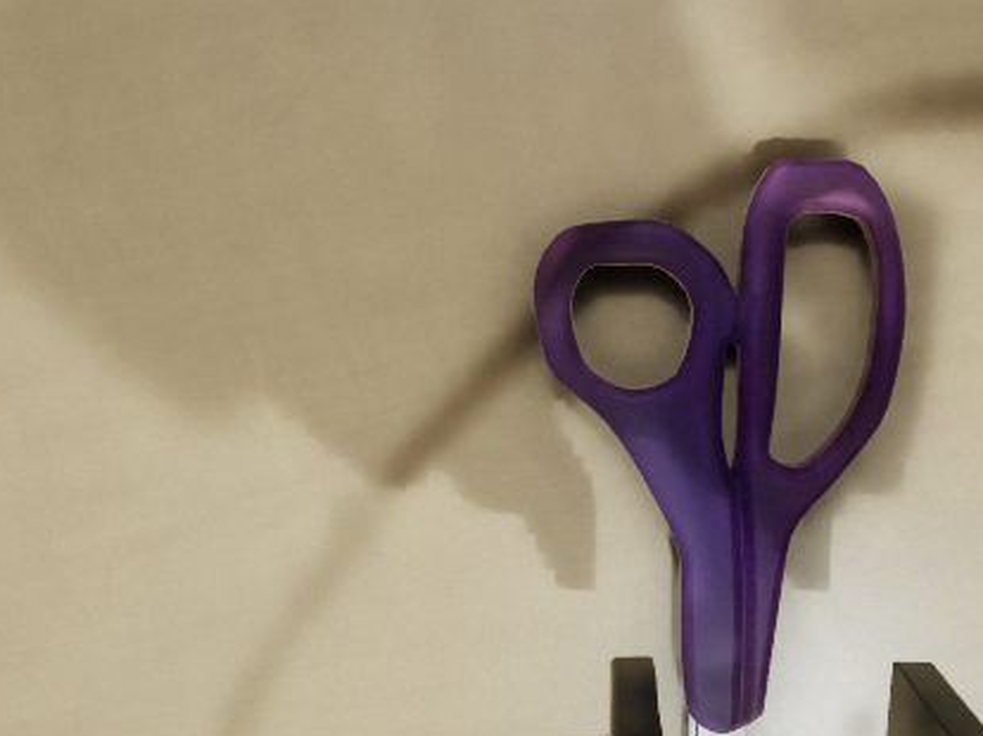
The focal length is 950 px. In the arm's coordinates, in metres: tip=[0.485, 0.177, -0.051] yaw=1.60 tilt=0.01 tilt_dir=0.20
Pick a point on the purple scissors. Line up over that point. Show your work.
Purple scissors: pixel (734, 556)
Spot straight below the gripper: (744, 649)
Offset right in the picture: about -0.003 m
Offset up in the picture: about 0.020 m
Picture right, in the arm's axes = (cos(yaw), sin(yaw)) = (cos(1.60), sin(1.60)) = (-0.029, 1.000)
Picture up, in the arm's axes = (-sin(yaw), cos(yaw)) = (-1.000, -0.029)
Move = offset right * picture right + offset up * picture up = -0.003 * (-0.029, 1.000) + 0.020 * (-1.000, -0.029) = (-0.020, -0.004) m
Target = tip + move = (0.485, 0.177) + (-0.020, -0.004) = (0.465, 0.173) m
Length of the move = sqrt((-0.020)^2 + (-0.004)^2) = 0.02040 m
Lined up before the move (within 0.02 m)? 0.02040 >= 0.02, so no
